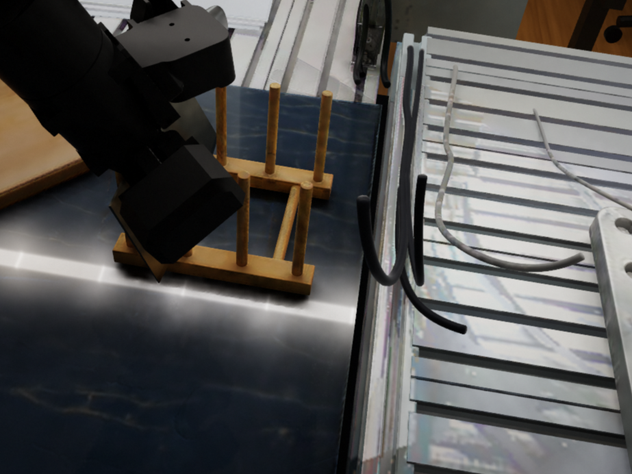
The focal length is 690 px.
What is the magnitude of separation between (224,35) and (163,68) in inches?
1.61

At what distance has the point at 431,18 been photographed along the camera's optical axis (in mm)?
1097

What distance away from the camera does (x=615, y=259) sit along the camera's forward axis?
1.558ft

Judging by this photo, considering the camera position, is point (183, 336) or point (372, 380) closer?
point (372, 380)

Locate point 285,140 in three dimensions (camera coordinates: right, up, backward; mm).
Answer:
(-29, 93, -670)

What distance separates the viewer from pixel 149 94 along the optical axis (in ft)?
1.270

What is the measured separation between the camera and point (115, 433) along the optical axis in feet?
1.460

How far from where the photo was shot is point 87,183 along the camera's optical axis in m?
0.603

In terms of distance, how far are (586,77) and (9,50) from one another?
55.4 cm

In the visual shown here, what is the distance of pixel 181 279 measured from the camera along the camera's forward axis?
538 millimetres

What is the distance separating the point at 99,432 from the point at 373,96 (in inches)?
17.77

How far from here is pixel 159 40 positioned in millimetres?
401

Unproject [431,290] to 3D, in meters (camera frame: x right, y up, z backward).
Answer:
(0.079, -0.036, -0.474)

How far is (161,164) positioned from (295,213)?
212 mm

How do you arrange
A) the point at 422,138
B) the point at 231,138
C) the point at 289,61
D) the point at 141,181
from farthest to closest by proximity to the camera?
the point at 289,61 > the point at 231,138 > the point at 422,138 > the point at 141,181

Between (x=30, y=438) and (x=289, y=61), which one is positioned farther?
(x=289, y=61)

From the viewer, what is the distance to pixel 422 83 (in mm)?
655
